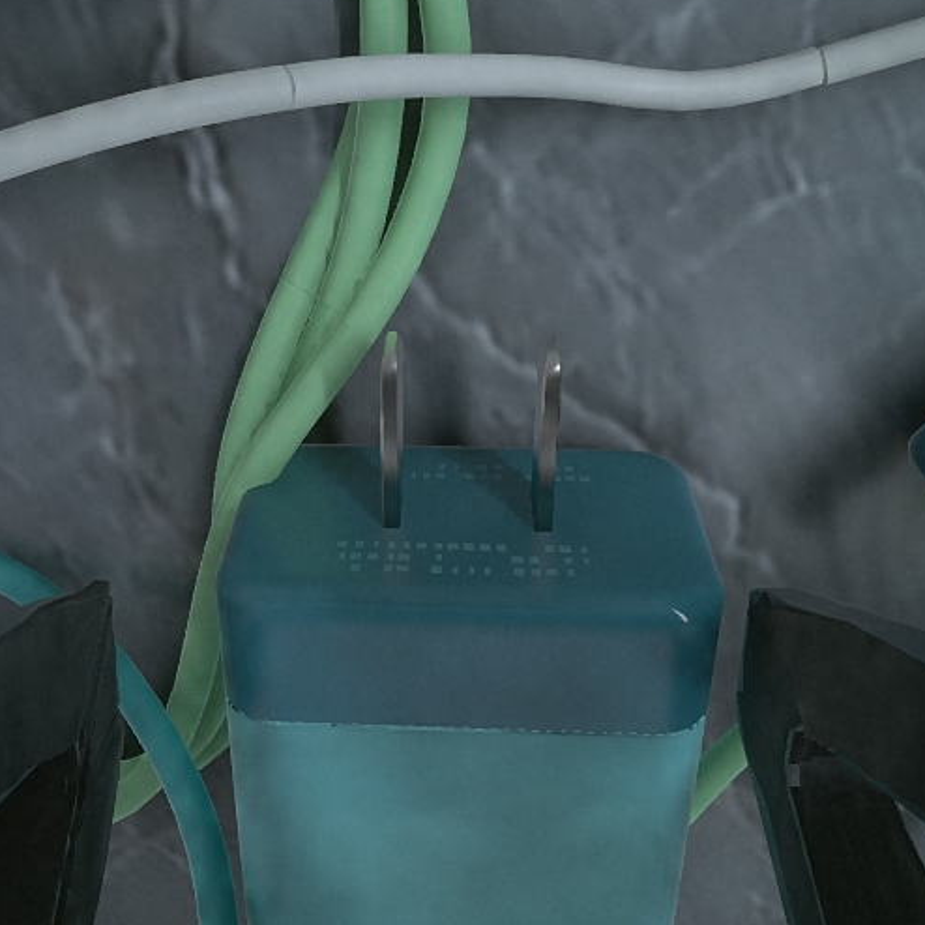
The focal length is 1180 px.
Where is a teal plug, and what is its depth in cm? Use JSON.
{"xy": [425, 676], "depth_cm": 9.3}
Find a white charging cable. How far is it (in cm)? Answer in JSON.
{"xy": [663, 88], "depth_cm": 9.4}
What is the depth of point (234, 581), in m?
0.093
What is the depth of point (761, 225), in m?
0.104
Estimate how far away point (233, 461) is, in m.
0.108
